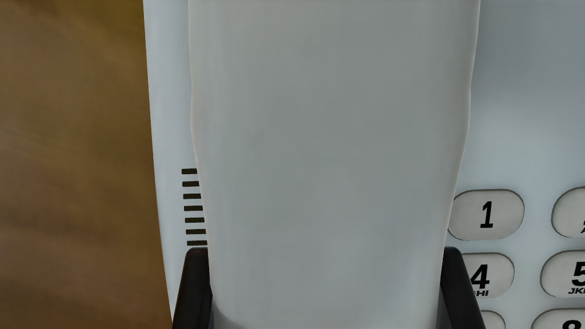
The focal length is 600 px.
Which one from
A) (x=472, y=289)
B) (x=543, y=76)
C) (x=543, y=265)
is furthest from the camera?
(x=543, y=265)

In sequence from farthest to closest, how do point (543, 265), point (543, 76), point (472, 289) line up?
1. point (543, 265)
2. point (543, 76)
3. point (472, 289)

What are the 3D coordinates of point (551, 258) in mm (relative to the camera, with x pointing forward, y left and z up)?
(159, -69, -25)

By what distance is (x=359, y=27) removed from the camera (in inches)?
3.68

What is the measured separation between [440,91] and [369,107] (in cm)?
1.2

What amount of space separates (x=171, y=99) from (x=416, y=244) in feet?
0.226

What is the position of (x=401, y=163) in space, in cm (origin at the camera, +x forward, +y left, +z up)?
(9.8, -1.8, 0.0)

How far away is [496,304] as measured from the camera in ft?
0.540

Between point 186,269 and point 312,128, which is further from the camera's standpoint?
point 186,269

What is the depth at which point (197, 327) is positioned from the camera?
105 millimetres

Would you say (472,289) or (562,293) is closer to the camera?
(472,289)

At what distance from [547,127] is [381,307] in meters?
0.069

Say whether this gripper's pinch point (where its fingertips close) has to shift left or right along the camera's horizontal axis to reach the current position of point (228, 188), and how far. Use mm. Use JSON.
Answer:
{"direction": "left", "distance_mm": 17}

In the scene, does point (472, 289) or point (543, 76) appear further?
point (543, 76)

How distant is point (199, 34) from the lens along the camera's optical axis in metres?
0.096

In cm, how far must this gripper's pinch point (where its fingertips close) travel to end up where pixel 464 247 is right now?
4.6

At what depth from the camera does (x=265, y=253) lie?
10.2 centimetres

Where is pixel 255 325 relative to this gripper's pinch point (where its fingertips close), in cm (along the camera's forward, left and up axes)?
(-2.5, 1.3, -0.6)

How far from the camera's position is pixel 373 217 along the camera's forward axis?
0.330 ft

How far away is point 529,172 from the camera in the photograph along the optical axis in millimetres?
149

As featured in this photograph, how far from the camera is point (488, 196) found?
5.88 inches

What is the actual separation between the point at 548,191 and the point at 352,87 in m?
0.081

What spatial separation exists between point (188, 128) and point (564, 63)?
89 millimetres

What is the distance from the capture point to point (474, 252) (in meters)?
0.158

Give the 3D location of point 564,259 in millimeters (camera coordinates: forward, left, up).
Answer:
(157, -72, -25)

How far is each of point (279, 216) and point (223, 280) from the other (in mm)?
17

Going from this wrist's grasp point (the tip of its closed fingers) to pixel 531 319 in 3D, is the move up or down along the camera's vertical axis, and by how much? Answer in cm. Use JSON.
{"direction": "down", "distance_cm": 2.0}
